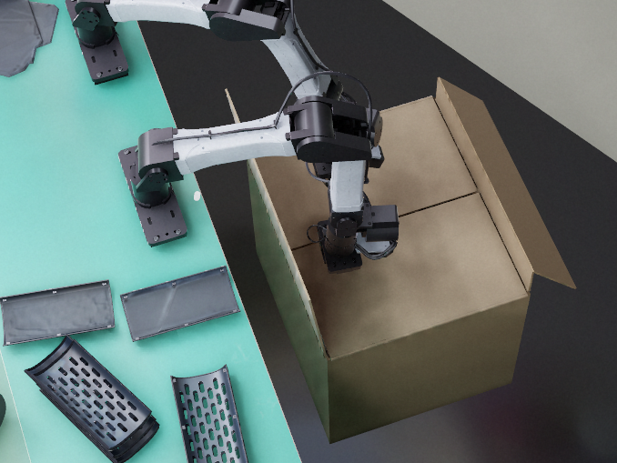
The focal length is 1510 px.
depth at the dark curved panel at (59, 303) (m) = 2.49
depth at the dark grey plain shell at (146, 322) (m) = 2.47
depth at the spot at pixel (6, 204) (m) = 2.60
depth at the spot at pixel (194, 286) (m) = 2.50
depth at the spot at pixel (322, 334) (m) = 2.82
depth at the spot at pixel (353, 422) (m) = 3.09
